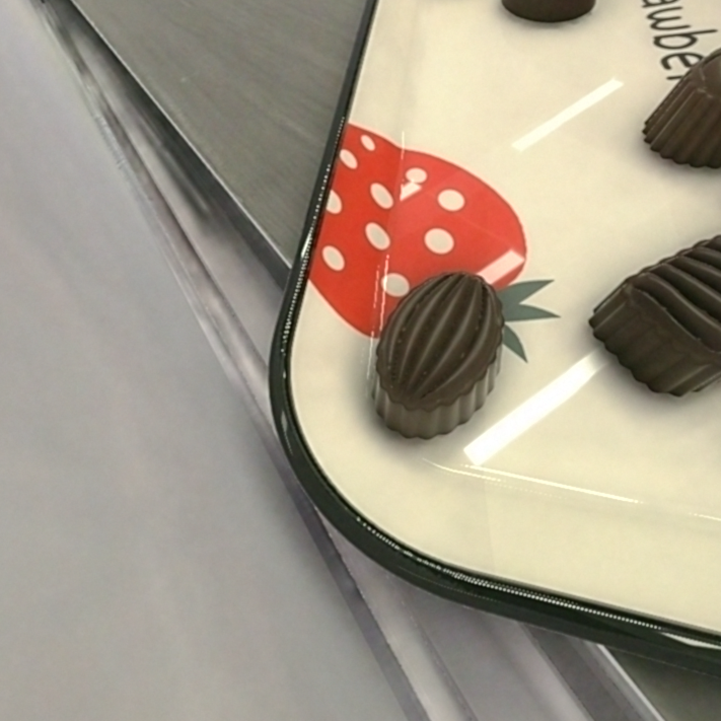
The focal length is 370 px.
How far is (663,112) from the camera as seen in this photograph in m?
0.108

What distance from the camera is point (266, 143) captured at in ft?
0.471

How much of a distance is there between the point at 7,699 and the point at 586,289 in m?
0.113

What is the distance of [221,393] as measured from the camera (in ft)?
0.353

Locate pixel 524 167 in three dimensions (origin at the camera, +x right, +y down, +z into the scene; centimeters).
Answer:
(4.7, -5.8, 11.5)

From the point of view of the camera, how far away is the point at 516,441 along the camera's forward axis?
0.280 ft

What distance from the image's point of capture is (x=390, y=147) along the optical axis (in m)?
0.123

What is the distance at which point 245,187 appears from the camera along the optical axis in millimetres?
135

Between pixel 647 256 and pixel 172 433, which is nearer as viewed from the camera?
pixel 172 433

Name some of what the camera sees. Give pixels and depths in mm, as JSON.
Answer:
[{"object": "dark oval chocolate", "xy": [449, 360], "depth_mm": 74}]

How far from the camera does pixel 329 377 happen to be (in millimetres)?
88

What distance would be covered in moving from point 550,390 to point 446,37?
0.494 ft

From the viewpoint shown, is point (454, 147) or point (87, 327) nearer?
point (87, 327)

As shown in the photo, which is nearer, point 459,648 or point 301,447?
point 301,447

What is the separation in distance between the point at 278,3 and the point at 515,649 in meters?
0.298

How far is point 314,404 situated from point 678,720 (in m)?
0.077

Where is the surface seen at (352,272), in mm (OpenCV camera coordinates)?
(-4, -25, 100)

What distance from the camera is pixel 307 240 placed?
94 millimetres
